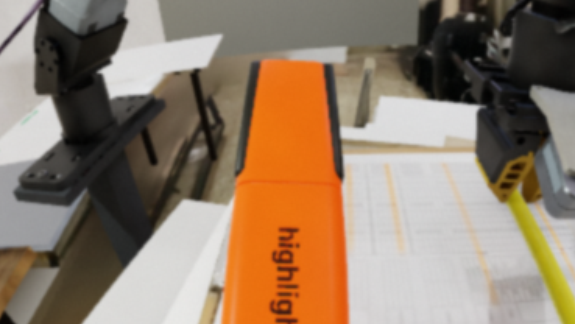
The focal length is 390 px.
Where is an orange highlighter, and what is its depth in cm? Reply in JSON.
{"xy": [271, 320], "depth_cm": 6.8}
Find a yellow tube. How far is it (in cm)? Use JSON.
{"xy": [536, 248], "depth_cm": 21.9}
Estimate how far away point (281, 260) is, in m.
0.07
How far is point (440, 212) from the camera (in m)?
0.27
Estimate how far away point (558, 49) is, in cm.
17.7
